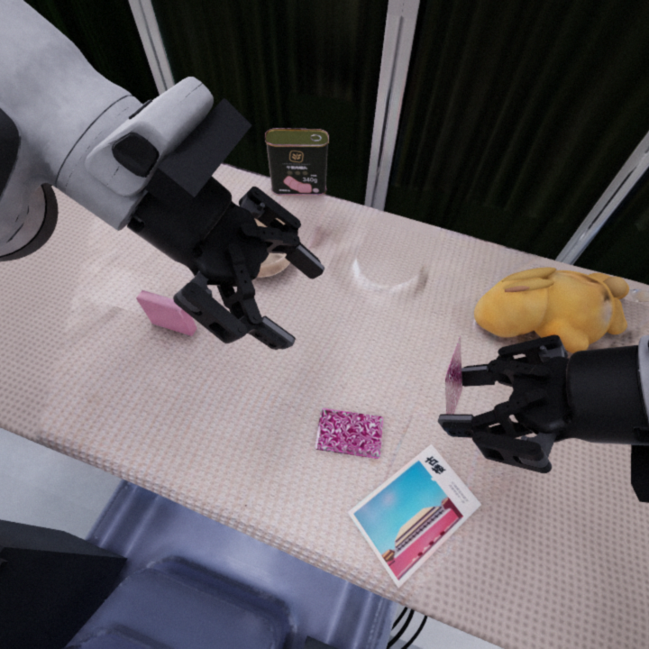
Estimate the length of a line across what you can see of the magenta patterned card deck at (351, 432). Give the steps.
True size ≈ 8.6 cm
Edges: (318, 428), (381, 437)
Size in the image = √((381 − 318)² + (437 − 428)²) = 64 px
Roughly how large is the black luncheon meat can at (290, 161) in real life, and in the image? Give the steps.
True size ≈ 11.0 cm
Edges: (268, 161), (327, 161)
Size in the image = 327 − 268 = 59 px
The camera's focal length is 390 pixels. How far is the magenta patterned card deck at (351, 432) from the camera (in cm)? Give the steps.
Depth = focal length × true size / size in the image = 390 × 8.6 / 64 = 52.4 cm
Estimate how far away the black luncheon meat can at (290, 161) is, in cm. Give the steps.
Depth = focal length × true size / size in the image = 390 × 11.0 / 59 = 72.7 cm
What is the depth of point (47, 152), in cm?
24.9
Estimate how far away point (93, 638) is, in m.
0.494
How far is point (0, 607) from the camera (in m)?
0.456
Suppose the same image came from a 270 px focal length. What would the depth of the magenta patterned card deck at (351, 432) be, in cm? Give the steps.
Depth = focal length × true size / size in the image = 270 × 8.6 / 64 = 36.3 cm
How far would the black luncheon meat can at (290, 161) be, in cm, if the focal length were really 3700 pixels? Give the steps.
Depth = focal length × true size / size in the image = 3700 × 11.0 / 59 = 689.8 cm
